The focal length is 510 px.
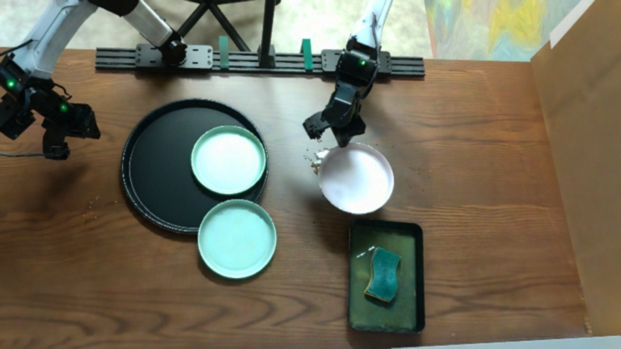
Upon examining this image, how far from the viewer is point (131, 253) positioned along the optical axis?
119.9 centimetres

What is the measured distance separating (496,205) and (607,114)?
13.63 inches

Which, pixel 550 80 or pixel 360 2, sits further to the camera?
pixel 360 2

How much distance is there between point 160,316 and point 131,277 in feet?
0.38

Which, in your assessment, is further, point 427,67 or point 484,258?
point 427,67

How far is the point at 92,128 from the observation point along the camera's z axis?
3.787ft

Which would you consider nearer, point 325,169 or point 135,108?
point 325,169

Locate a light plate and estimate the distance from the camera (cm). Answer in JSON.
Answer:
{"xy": [224, 232], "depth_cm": 122.0}

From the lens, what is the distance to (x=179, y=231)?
1.21 metres

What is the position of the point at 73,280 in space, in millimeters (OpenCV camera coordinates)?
(-544, 244, 1162)

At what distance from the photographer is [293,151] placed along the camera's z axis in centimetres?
134.2

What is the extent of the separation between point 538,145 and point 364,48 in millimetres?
700

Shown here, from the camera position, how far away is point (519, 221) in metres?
1.36

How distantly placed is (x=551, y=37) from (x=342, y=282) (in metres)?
0.92

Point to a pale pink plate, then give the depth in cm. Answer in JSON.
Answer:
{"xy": [356, 179], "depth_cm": 123.6}

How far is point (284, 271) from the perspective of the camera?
1.23 meters

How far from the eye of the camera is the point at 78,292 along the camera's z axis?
1155 millimetres

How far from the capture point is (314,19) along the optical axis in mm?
2385

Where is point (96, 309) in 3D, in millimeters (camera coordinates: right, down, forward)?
(-484, 307, 1147)
